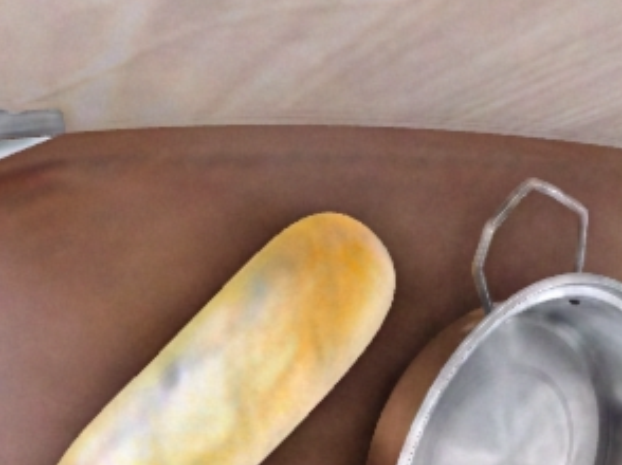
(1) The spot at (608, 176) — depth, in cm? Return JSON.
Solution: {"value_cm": 16.3}
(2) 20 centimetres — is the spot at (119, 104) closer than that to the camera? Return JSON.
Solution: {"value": true}
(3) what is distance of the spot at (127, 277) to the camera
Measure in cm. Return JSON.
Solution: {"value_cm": 11.9}
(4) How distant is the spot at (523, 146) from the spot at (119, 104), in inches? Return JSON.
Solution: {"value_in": 4.7}
